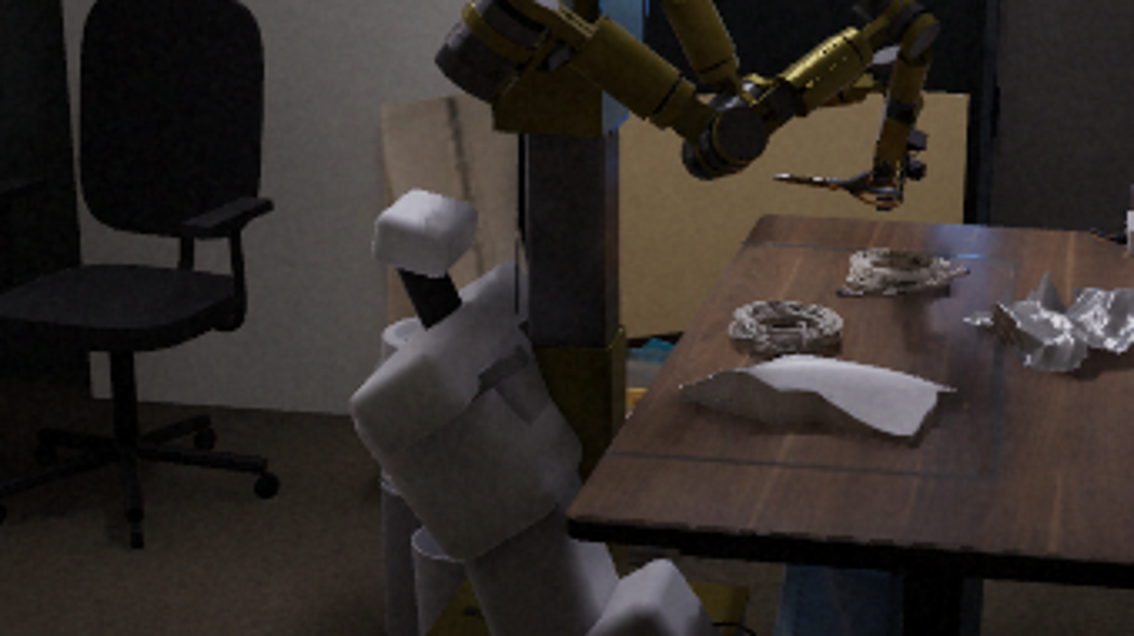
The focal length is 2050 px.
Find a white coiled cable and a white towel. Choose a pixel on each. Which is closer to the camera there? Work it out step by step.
White coiled cable: at (811, 336), depth ≈ 294.9 cm
White towel: at (774, 389), depth ≈ 265.5 cm
Comparison: 265.5 < 294.9
Closer: white towel
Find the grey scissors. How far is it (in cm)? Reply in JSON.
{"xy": [851, 185], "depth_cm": 314.2}
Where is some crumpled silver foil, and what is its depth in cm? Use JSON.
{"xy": [1098, 316], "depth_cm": 302.6}
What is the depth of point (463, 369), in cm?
292.9
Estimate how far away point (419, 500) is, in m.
3.028
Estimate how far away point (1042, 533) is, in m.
2.343
